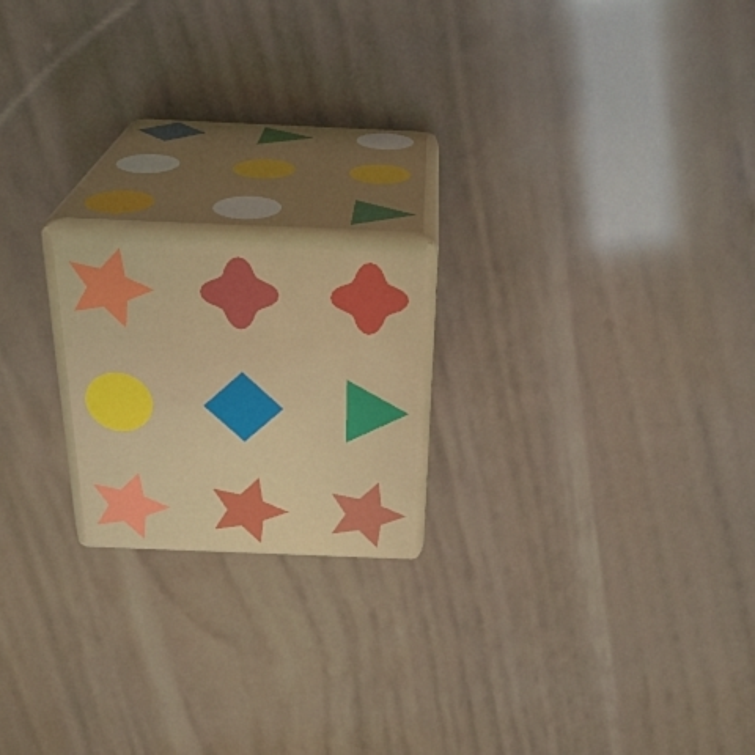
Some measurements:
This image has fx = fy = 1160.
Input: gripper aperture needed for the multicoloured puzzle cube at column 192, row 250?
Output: Maybe 5.7 centimetres.
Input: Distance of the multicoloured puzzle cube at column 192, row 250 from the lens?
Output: 16.7 centimetres.
